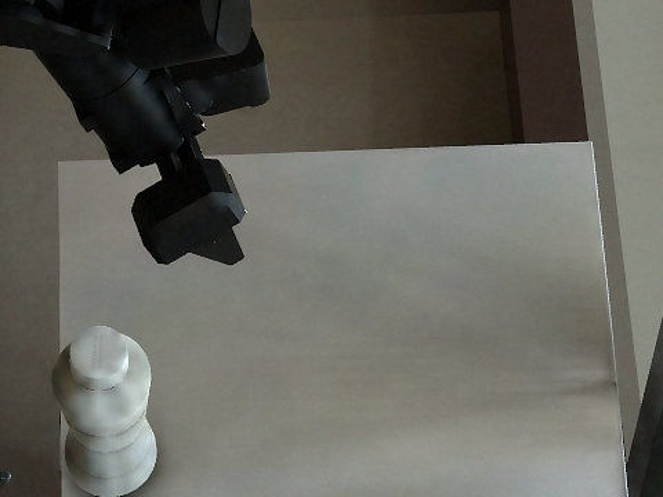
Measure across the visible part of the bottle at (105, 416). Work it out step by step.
True size ≈ 5.5 cm
Edge pixels: (67, 423), (146, 409)
Apparent size = √((146 - 67)² + (423 - 409)²) = 80 px
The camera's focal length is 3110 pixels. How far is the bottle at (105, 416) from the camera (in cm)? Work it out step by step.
Distance = focal length · true size / apparent size = 3110 · 5.5 / 80 = 213.8 cm
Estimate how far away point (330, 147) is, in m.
3.164
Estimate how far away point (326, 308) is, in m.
2.262
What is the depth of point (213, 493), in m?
2.191
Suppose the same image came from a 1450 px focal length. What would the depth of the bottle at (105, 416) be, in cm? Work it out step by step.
Distance = focal length · true size / apparent size = 1450 · 5.5 / 80 = 99.7 cm
